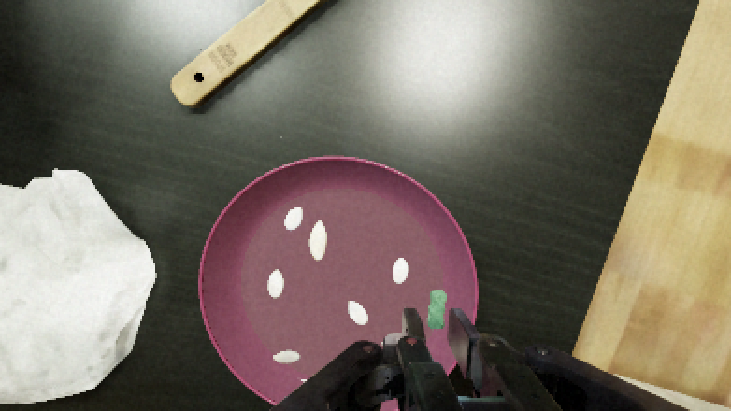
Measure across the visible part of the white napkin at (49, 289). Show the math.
Actual size ≈ 16.0 cm
Edges: (34, 179), (65, 395)
Size in the image = sqrt((65 - 34)^2 + (395 - 179)^2) = 218 px
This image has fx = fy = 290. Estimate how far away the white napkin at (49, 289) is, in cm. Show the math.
Depth = focal length * actual size / size in the image = 290 * 16.0 / 218 = 21.3 cm
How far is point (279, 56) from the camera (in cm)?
18.5
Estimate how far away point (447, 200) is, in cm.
20.1
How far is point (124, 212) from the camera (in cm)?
20.3
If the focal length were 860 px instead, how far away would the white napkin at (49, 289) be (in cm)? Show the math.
Depth = focal length * actual size / size in the image = 860 * 16.0 / 218 = 63.1 cm
